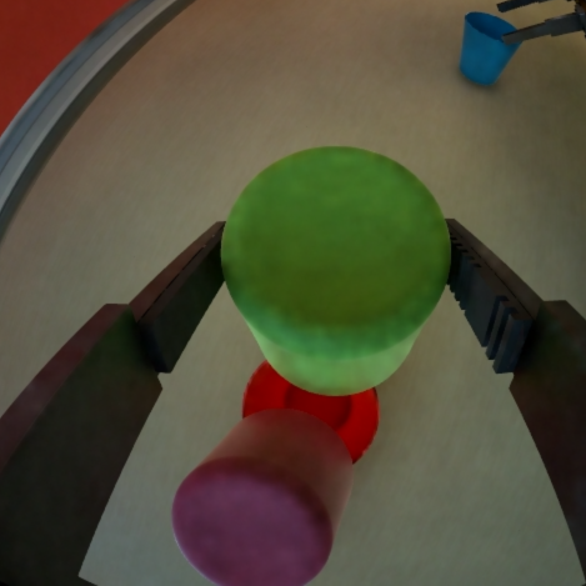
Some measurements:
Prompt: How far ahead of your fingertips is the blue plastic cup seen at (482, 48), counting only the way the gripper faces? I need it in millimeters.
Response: 295 millimeters

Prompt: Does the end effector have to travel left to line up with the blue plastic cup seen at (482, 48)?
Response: No

